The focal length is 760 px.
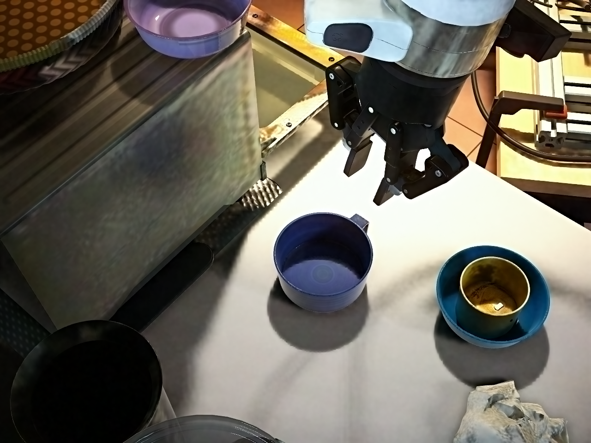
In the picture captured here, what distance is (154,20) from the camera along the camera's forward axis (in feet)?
2.363

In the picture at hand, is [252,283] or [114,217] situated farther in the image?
[252,283]

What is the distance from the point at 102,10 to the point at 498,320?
0.483 meters

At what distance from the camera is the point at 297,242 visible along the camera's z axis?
87.3 centimetres

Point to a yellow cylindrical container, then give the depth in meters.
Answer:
(502, 287), 0.828 meters

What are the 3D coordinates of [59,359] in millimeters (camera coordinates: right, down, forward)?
(-200, 117, 641)

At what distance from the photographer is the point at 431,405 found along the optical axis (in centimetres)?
77.2

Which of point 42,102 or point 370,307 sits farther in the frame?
point 370,307

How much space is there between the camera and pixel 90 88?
2.237 ft

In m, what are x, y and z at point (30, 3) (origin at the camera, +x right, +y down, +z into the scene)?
(-0.259, -0.212, 0.738)

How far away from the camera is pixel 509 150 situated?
1.167m

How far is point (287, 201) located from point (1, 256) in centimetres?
36.3

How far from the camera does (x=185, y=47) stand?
0.665 meters

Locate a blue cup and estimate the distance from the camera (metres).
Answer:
(330, 268), 0.862 metres

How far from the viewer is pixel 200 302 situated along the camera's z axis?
846mm

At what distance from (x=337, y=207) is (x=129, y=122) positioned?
0.330 m

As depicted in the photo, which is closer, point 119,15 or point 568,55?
point 119,15

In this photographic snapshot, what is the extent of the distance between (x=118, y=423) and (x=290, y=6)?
2.014 m

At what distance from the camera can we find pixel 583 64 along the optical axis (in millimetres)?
1266
